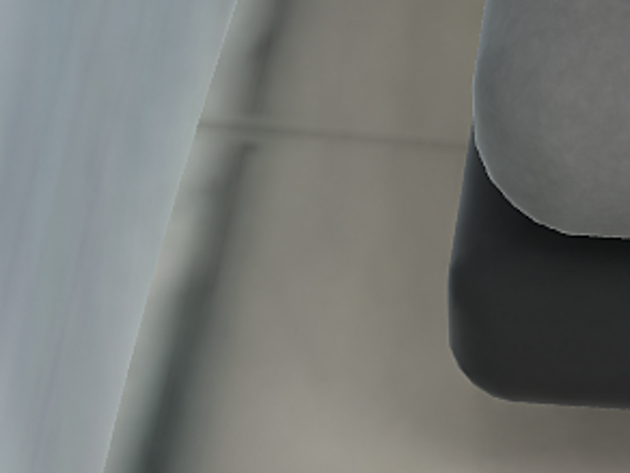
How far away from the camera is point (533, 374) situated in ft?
7.29

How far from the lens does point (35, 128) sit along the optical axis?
2.01 meters

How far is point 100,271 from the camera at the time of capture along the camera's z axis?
2157 mm

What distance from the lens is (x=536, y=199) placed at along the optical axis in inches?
85.84

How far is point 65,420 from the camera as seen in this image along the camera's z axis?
2.12 metres

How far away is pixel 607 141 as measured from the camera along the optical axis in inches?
84.91

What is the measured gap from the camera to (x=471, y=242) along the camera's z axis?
221.9 cm

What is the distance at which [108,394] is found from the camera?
2.19 meters

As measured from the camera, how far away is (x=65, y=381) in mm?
2110
